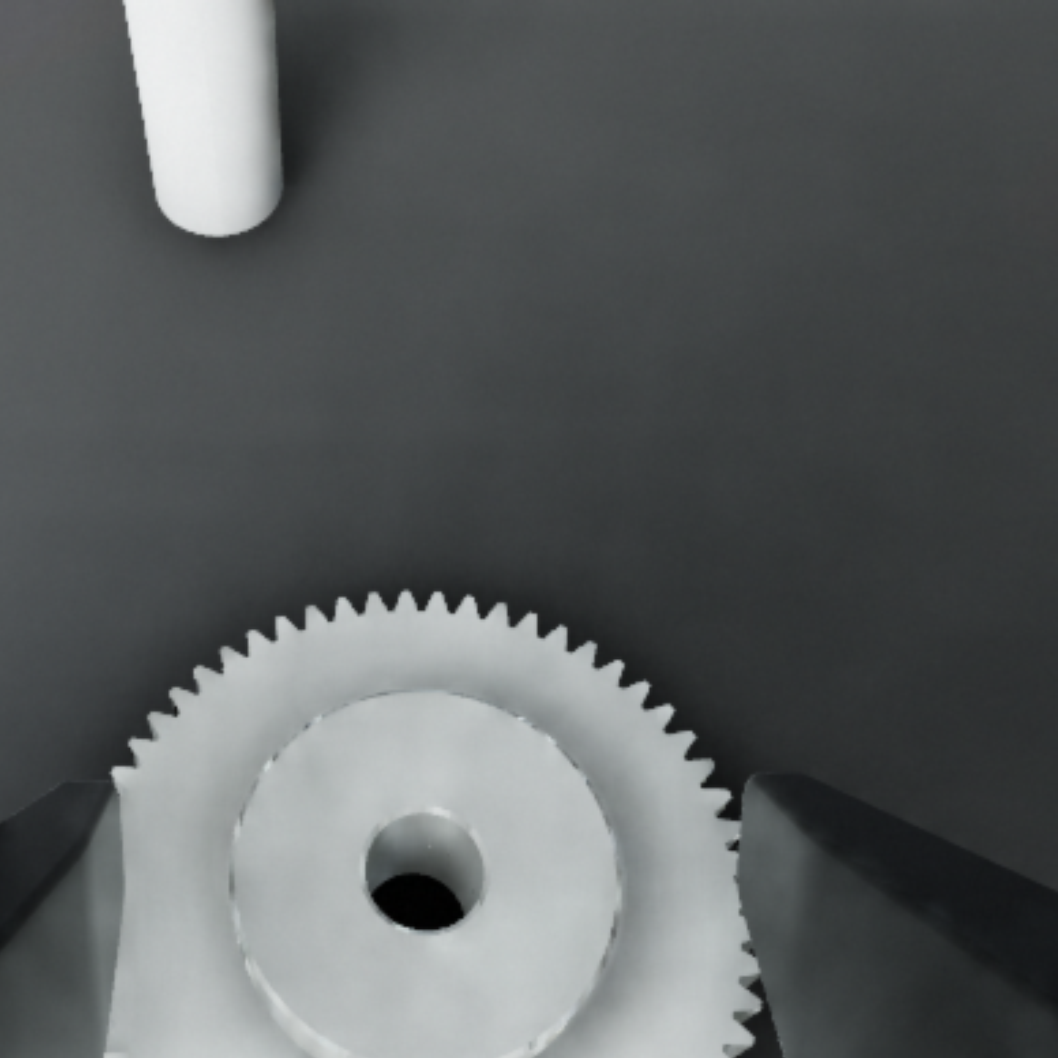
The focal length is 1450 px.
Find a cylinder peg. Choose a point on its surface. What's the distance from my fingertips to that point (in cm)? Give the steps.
Where the fingertips would meet: at (430, 843), depth ~ 11.2 cm
Cylinder peg: at (197, 96), depth ~ 15.9 cm
Ahead = object depth - fingertip depth = 15.9 - 11.2 = 4.7 cm
Right of the fingertips ~ -2.2 cm
Down from the fingertips ~ -7.2 cm
Distance = sqrt(ahead**2 + right**2 + down**2) = sqrt(4.7**2 + (-2.2)**2 + (-7.2)**2) = 8.9 cm
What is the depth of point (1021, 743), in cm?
14.9
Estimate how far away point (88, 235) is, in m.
0.181
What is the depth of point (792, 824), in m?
0.099
